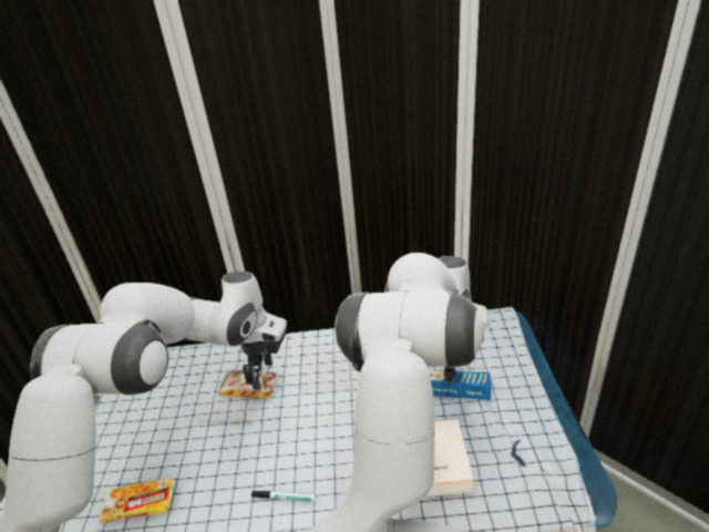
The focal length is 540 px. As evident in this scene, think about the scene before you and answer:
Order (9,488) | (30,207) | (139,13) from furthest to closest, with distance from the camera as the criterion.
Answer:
1. (30,207)
2. (139,13)
3. (9,488)

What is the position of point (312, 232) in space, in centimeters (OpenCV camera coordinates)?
(-15.8, -12.8, 205.7)

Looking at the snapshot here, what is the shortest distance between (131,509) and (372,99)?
1.357m

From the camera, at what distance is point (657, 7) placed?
1.130 meters

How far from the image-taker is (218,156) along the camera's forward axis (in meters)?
1.639

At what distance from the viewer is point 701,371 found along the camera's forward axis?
143.4 centimetres

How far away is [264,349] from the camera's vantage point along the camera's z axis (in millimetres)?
1371

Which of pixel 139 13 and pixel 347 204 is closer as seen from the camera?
pixel 139 13

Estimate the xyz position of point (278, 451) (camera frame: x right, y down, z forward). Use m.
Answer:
(-0.187, 0.457, 1.334)

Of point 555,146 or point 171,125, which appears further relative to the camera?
point 171,125

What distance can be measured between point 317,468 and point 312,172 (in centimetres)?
105.1

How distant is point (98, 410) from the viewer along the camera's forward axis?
4.900 ft

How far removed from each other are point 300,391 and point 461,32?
1.062 meters

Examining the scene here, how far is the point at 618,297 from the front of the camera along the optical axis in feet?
4.934

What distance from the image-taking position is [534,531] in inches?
44.18

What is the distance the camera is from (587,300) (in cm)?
159.9

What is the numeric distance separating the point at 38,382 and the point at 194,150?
977 millimetres
